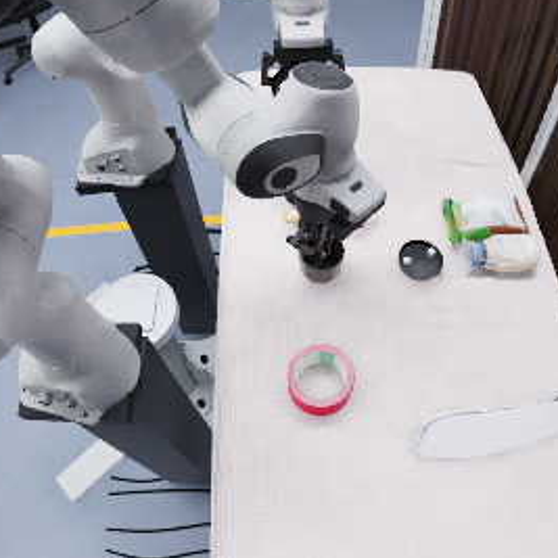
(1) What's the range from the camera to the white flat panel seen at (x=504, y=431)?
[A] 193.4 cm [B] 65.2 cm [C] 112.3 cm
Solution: [B] 65.2 cm
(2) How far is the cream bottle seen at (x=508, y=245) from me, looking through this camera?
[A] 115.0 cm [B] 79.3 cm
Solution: [B] 79.3 cm
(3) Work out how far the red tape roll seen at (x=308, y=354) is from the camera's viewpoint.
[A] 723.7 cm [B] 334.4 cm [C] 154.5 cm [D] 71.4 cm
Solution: [D] 71.4 cm
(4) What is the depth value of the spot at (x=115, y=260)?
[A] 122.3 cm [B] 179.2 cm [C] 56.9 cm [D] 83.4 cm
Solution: [B] 179.2 cm
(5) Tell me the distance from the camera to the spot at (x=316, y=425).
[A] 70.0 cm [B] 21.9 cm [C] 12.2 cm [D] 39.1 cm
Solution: [A] 70.0 cm
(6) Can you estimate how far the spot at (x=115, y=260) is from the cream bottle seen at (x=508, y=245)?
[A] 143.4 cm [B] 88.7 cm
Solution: [A] 143.4 cm
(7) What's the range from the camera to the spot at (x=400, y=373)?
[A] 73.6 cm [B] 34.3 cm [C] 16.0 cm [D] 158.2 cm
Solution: [A] 73.6 cm
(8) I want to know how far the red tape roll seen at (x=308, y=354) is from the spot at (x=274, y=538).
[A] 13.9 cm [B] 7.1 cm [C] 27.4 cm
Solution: [C] 27.4 cm
